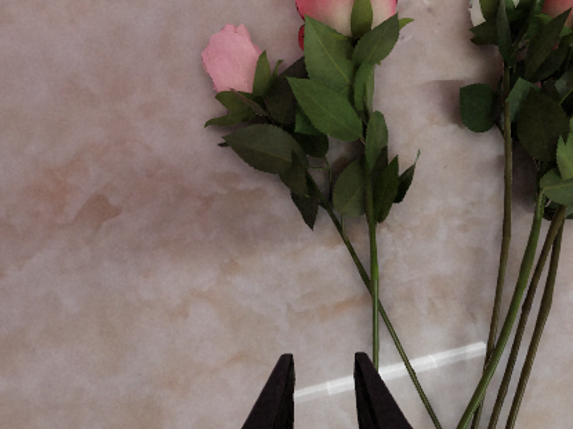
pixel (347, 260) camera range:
17.8 centimeters
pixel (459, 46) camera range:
17.5 centimeters
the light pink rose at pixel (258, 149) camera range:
16.5 centimeters
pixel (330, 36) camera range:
14.9 centimeters
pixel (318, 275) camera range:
18.1 centimeters
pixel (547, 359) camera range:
14.7 centimeters
